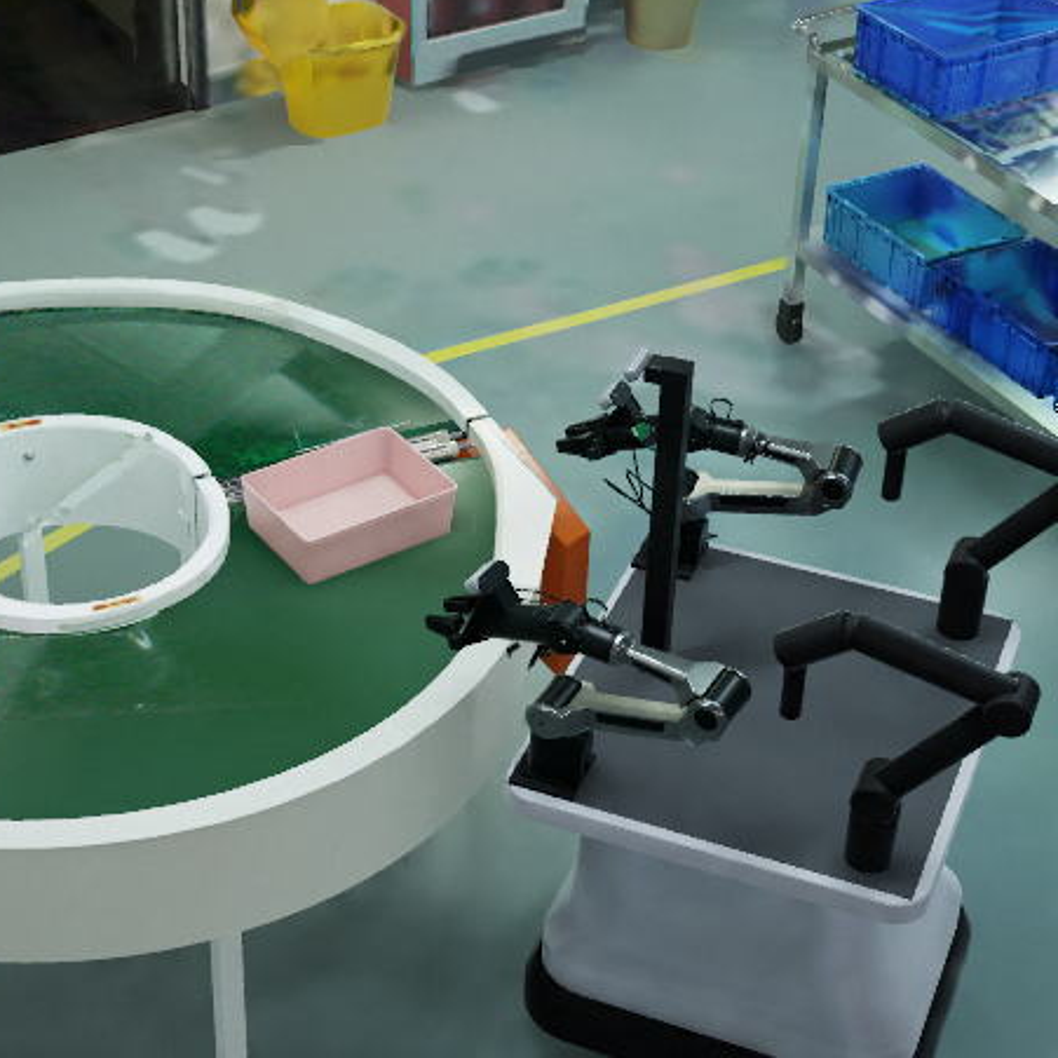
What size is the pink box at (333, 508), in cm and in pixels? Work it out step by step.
Actual span ≈ 33.4 cm
Edge pixels: (260, 535), (440, 471)
Span in pixels = sqrt((440 - 260)^2 + (535 - 471)^2) = 191 px
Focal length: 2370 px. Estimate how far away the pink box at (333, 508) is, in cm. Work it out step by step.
Depth = focal length * actual span / span in pixels = 2370 * 33.4 / 191 = 414.4 cm
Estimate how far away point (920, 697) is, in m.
3.802
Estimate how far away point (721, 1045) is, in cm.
389.6
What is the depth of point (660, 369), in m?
3.542
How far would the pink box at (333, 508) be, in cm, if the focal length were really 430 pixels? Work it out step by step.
Depth = focal length * actual span / span in pixels = 430 * 33.4 / 191 = 75.2 cm
